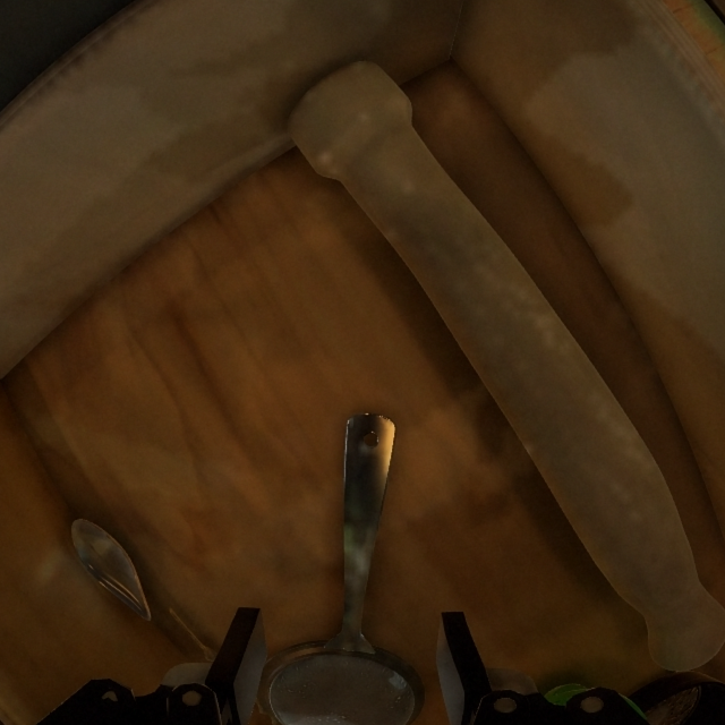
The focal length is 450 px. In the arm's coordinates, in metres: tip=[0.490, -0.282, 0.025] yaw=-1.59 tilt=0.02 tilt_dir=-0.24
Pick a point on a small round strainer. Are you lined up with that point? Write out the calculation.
Small round strainer: pixel (364, 705)
Where the gripper would land: (354, 574)
Offset right in the picture ~ 0.004 m
Offset up in the picture ~ -0.066 m
Picture right, in the arm's axes = (cos(yaw), sin(yaw)) = (cos(-1.59), sin(-1.59)) = (-0.019, -1.000)
Picture up, in the arm's axes = (-sin(yaw), cos(yaw)) = (1.000, -0.019)
Move = offset right * picture right + offset up * picture up = 0.004 * (-0.019, -1.000) + (-0.066) * (1.000, -0.019) = (-0.066, -0.003) m
Goal = tip + move = (0.490, -0.282) + (-0.066, -0.003) = (0.424, -0.285) m
Distance to move = sqrt((-0.066)**2 + (-0.003)**2) = 0.066 m
Lined up (within 0.02 m)? 0.066 >= 0.02, so no
